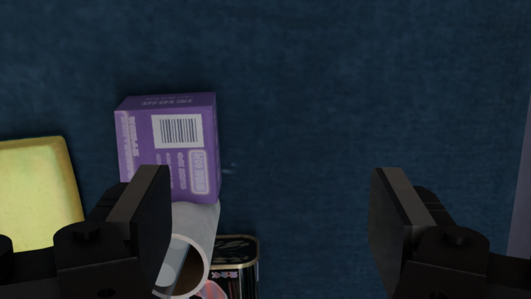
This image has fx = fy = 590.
What left-right shift would put the TCP in line with the point at 284,138? Use mm.

Right: 11 millimeters.

What left-right shift would put the TCP in line with the point at 512,141? Use mm.

Right: 186 millimeters.

What left-right shift would put the TCP in line with the point at 522,28? Use mm.

Right: 182 millimeters.

